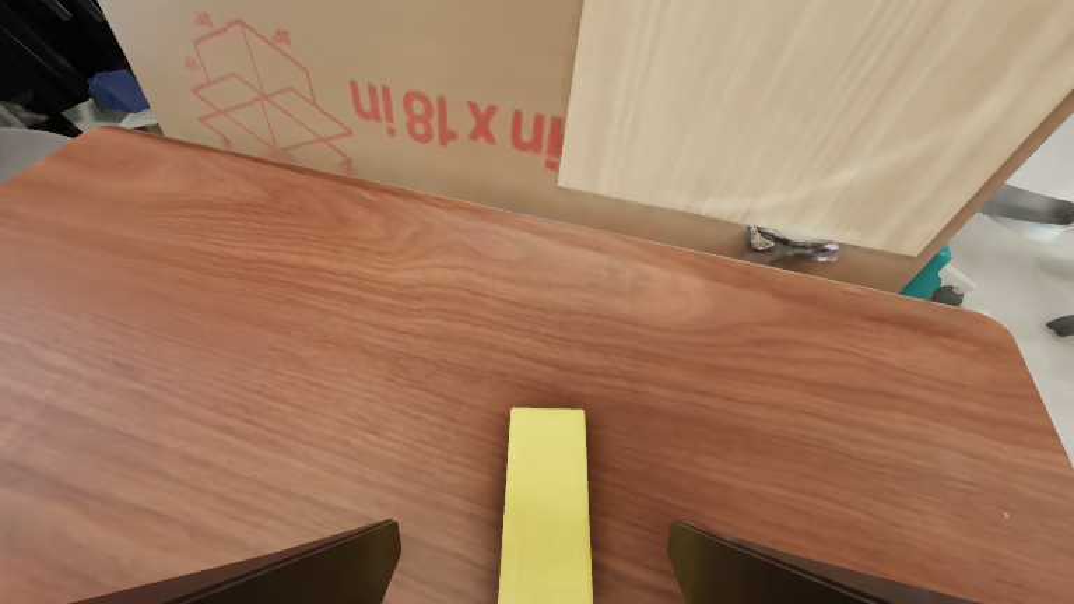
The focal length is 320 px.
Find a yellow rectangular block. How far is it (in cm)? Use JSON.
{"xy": [533, 533], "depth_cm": 10.5}
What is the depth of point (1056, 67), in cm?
13.4
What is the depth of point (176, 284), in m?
0.172
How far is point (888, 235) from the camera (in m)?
0.183
